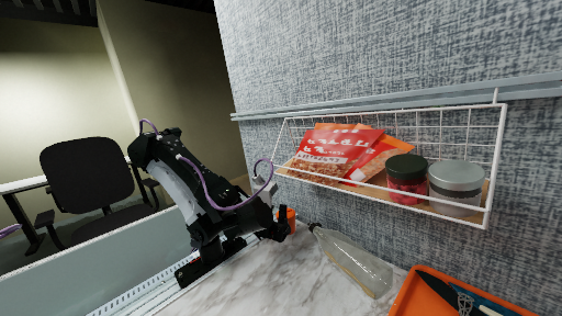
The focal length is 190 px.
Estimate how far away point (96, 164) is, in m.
1.53
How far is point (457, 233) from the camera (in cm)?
38.4
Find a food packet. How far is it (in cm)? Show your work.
Position in the image: (358, 170)
Edge pixels: (368, 148), (382, 168)
Size in the image = sqrt((382 - 368)^2 + (168 - 148)^2) = 24 px
Physical size ≈ 5.0 cm
Depth = focal length * physical size / size in the image = 190 * 5.0 / 24 = 39.6 cm
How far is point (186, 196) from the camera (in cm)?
49.9
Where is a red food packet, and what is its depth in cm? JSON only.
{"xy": [346, 146], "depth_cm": 42.5}
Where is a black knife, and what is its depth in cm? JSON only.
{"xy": [439, 284], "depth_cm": 38.4}
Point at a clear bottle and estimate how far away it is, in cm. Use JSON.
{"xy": [374, 270], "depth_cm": 38.8}
